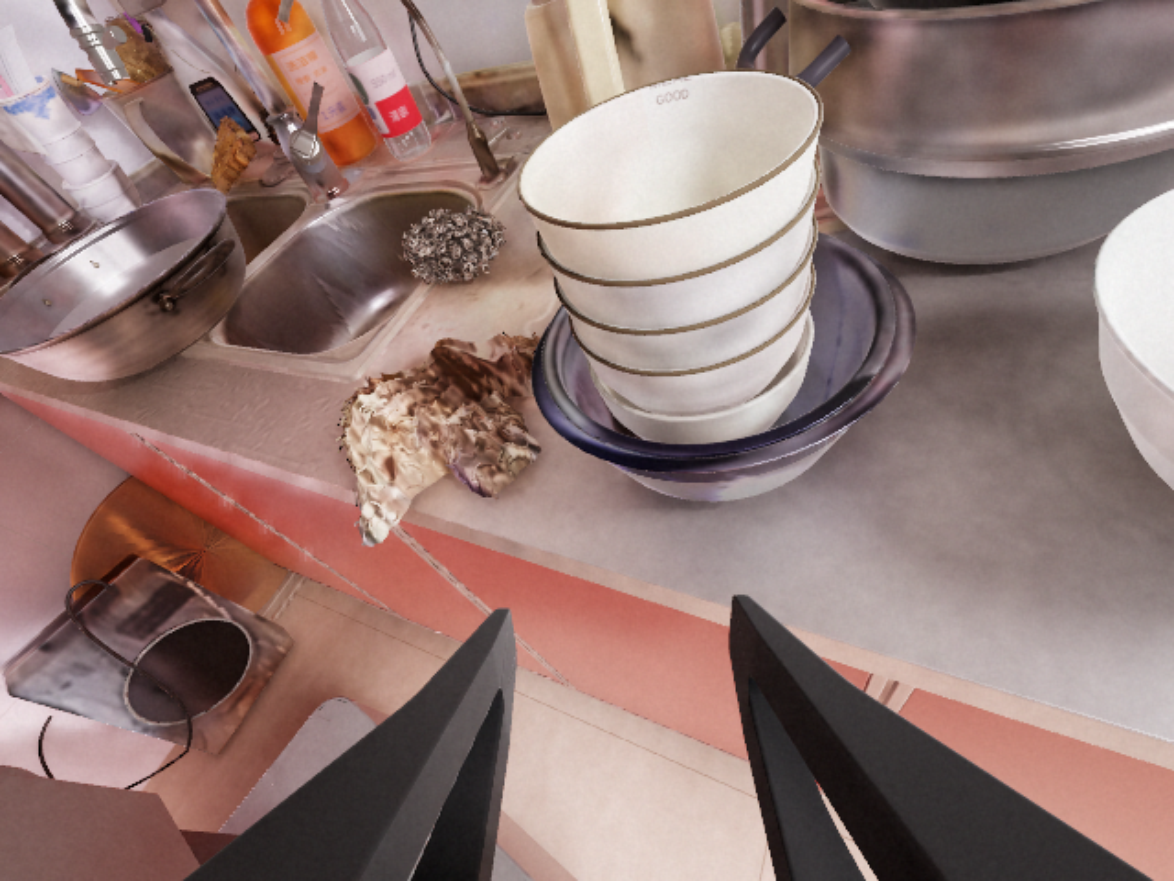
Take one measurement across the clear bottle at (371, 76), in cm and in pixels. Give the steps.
Physical span ~ 6.2 cm
Edges: (354, 86), (397, 64)
Apparent span = sqrt((397 - 354)**2 + (86 - 64)**2) = 48 px
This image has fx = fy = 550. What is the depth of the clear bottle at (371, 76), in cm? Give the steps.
Depth = focal length * physical span / apparent span = 550 * 6.2 / 48 = 71.0 cm
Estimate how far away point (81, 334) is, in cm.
50.0
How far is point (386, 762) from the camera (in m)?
0.063
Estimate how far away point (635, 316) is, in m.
0.210
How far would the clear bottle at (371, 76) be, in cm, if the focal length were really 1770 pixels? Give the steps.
Depth = focal length * physical span / apparent span = 1770 * 6.2 / 48 = 228.6 cm
